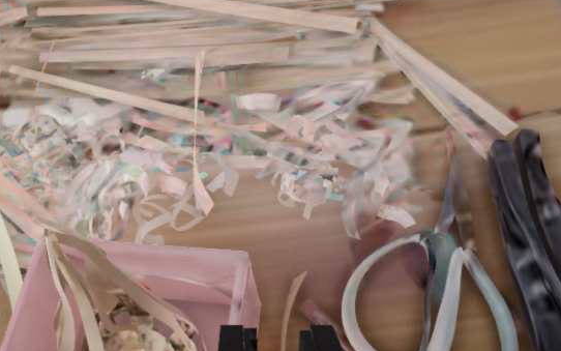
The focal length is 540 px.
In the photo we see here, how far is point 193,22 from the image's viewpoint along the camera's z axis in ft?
1.383

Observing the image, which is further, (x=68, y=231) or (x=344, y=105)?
(x=344, y=105)

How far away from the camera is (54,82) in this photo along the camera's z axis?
403 millimetres

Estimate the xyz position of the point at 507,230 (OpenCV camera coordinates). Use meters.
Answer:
(0.123, 0.031, 0.306)

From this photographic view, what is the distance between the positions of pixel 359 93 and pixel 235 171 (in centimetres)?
10.0

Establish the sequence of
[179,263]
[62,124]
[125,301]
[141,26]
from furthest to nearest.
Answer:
1. [141,26]
2. [62,124]
3. [125,301]
4. [179,263]

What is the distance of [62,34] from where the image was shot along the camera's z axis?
0.442 metres

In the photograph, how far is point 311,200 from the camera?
1.082ft

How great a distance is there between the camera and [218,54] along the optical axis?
0.401 metres

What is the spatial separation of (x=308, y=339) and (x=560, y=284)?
19.3cm

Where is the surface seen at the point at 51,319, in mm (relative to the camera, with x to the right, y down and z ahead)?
(-119, 74, 266)

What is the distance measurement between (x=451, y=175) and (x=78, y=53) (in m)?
0.287

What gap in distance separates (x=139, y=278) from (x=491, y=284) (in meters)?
0.187

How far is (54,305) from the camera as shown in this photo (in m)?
0.269

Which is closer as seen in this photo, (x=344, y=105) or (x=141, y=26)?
(x=344, y=105)

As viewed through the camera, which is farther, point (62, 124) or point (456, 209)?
point (62, 124)

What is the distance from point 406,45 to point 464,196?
13.2 centimetres

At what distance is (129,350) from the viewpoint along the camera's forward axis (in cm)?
28.5

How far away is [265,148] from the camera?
1.119ft

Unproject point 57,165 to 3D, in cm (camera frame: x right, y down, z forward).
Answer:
(-15.0, -0.7, 35.3)

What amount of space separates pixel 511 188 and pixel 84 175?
10.19 inches

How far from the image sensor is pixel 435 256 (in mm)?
300

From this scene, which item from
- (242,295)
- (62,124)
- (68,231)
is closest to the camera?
(68,231)
